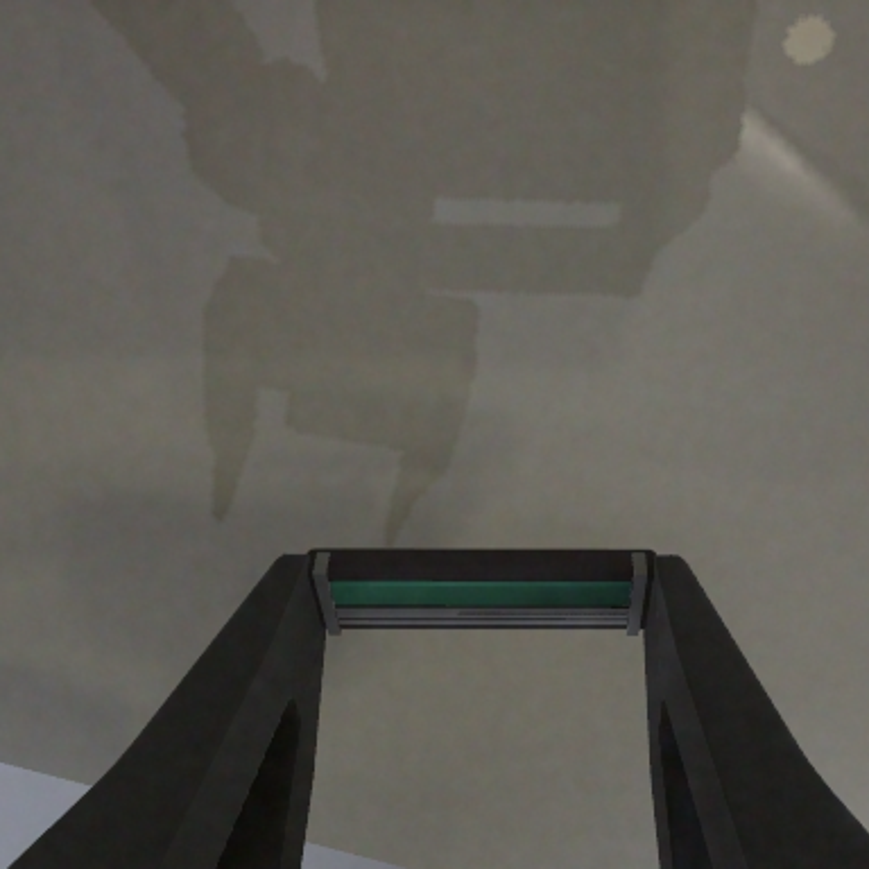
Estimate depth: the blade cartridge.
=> 10.5 centimeters
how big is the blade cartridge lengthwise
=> 3.7 centimeters
